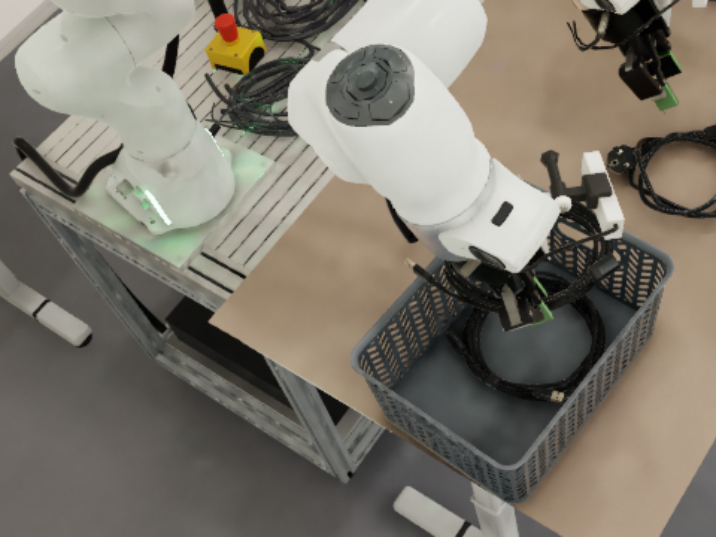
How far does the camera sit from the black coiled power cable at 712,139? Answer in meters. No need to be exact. Roughly 1.2 m from the viewpoint.
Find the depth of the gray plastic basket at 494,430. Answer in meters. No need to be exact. 1.1 m from the camera.
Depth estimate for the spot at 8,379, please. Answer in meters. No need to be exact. 2.4 m.
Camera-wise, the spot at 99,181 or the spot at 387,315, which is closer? That's the spot at 387,315.
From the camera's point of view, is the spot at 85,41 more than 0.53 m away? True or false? True
